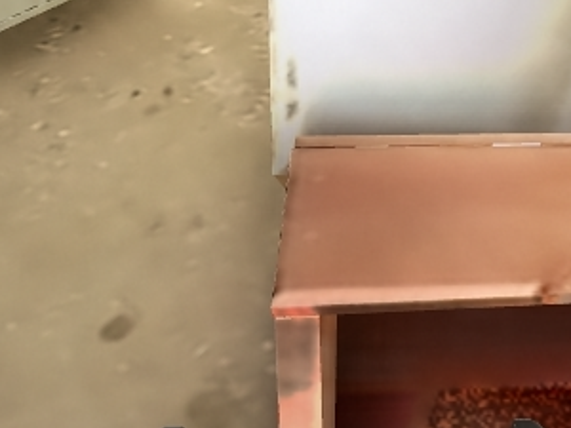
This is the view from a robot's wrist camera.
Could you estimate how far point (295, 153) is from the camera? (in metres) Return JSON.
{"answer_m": 0.122}
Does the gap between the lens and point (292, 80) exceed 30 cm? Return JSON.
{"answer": false}
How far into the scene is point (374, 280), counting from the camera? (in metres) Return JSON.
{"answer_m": 0.101}
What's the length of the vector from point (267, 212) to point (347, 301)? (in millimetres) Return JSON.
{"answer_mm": 70}
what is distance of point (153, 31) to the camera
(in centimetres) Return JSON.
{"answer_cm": 20.0}
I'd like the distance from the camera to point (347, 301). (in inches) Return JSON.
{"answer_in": 3.9}
